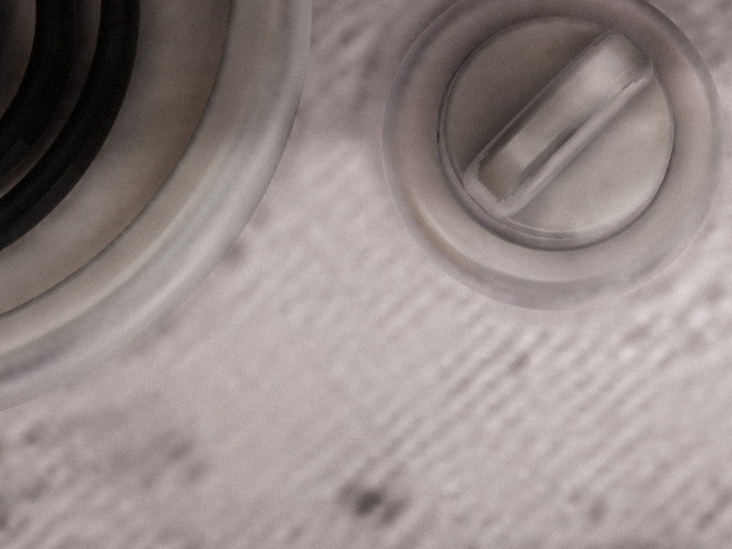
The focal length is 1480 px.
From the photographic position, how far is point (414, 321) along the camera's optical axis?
0.231 m

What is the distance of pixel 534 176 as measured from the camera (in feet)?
0.706

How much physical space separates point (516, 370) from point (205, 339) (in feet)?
0.160

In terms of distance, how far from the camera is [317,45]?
240mm

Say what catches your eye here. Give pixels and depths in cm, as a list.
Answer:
- stove knob [525, 107]: 21.7 cm

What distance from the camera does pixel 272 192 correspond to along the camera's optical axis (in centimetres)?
23.6

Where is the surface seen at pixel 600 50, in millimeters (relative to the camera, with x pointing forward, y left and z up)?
(217, -34, 33)

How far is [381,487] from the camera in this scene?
0.227m

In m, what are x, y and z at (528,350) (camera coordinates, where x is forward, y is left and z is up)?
(0.230, -0.025, -0.012)

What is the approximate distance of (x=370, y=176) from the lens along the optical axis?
0.236 meters

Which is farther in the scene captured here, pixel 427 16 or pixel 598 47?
pixel 427 16

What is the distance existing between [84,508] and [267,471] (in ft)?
0.094

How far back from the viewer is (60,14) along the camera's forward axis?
224mm

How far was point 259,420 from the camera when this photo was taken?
0.753 feet
